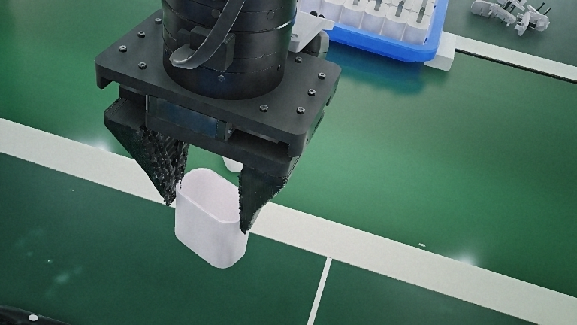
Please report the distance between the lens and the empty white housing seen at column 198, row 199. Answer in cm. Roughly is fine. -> 36
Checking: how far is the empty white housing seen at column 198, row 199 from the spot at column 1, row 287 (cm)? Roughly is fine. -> 15
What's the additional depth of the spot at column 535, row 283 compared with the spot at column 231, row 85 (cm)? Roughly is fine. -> 23
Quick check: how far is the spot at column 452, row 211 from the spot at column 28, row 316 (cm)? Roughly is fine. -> 36
